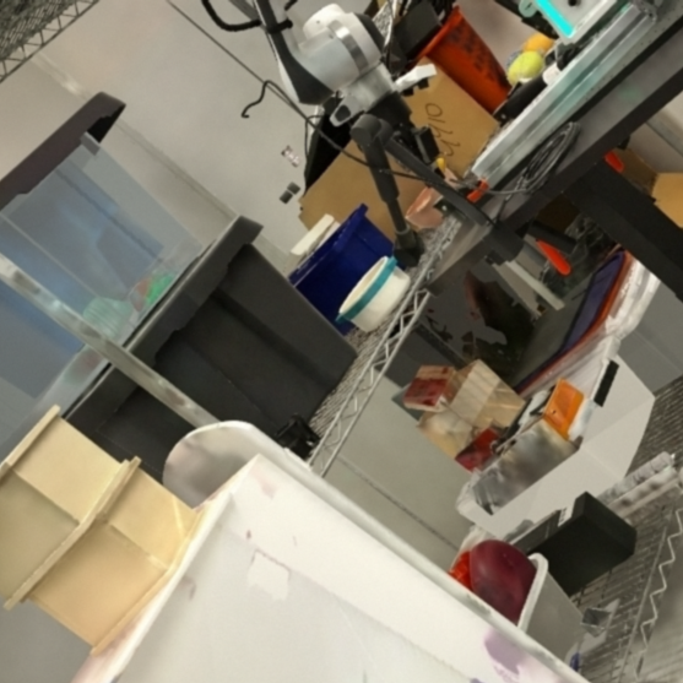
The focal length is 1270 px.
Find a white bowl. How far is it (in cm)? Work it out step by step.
Position in the image: (377, 307)
Opposite edges: (353, 323), (398, 268)
Size in the image = √((398 - 353)² + (323 - 268)²) = 71 px
Actual size ≈ 12.0 cm
Distance from the camera = focal length × actual size / size in the image = 1270 × 12.0 / 71 = 214.6 cm
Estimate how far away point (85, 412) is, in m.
1.820
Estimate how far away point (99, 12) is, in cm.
312.7
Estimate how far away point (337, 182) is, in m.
2.560
